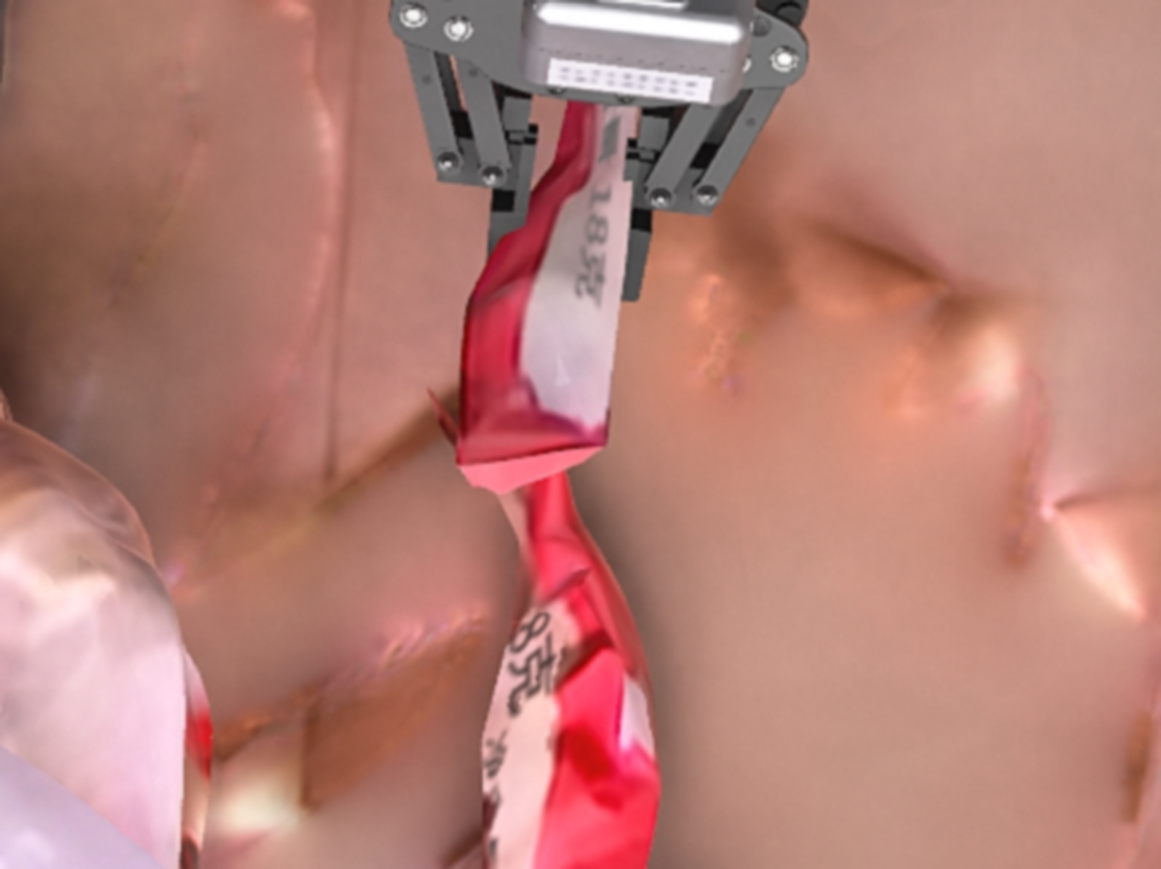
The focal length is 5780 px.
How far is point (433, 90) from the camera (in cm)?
125.2
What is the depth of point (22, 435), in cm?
126.2
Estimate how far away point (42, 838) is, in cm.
120.2
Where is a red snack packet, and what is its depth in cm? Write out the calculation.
Pixel: (561, 677)
Endpoints: (499, 669), (648, 669)
Span in pixels = 648 - 499 = 149 px
Actual span ≈ 3.5 cm
Distance from the camera = focal length * actual span / span in pixels = 5780 * 3.5 / 149 = 135.8 cm
